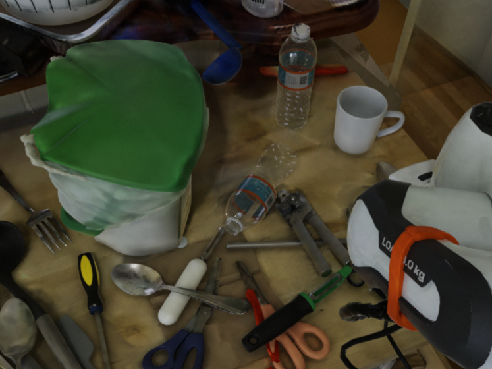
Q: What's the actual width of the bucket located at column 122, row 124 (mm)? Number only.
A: 208
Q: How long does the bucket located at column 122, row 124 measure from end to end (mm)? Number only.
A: 293
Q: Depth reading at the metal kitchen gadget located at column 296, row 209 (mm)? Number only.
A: 896
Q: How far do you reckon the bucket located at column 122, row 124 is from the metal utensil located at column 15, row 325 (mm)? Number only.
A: 303
